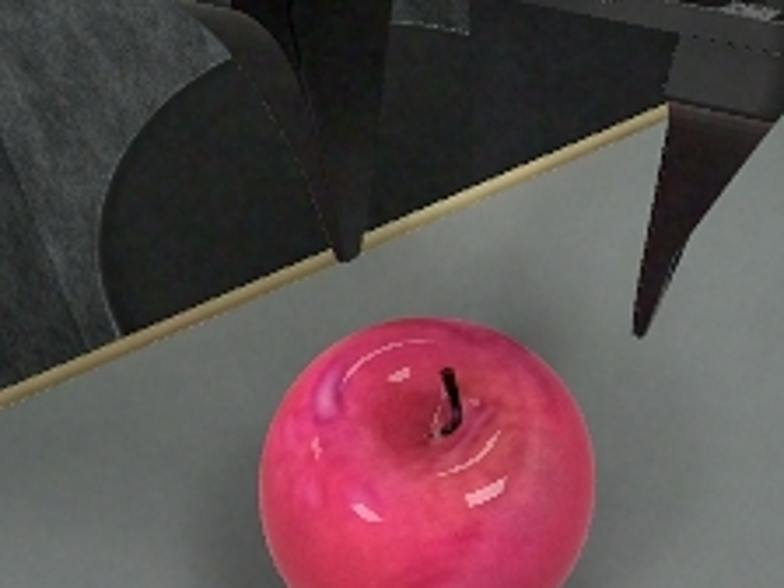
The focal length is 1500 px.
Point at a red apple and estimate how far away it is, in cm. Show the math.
Pixel: (453, 537)
Edges: (259, 488), (594, 488)
Size in the image = 594 - 259 = 335 px
True size ≈ 7.8 cm
Depth = focal length · true size / size in the image = 1500 · 7.8 / 335 = 34.9 cm
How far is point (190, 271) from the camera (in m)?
1.196
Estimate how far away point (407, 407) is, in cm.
35.4
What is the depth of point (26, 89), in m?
1.643
